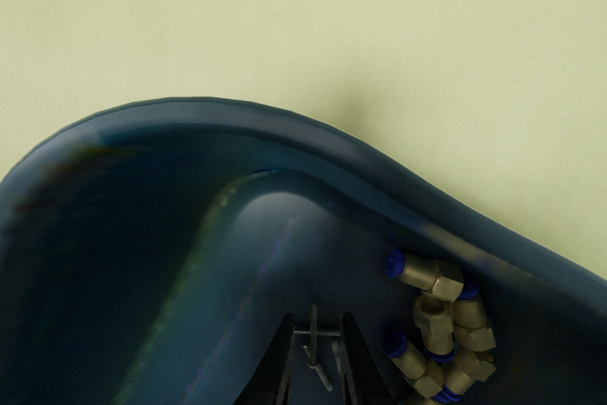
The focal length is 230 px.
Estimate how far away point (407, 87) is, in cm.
9.1
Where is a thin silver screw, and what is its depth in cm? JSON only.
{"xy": [313, 336], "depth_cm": 10.9}
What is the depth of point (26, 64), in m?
0.096
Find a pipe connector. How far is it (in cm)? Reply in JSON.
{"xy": [427, 383], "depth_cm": 10.2}
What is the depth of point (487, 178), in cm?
9.7
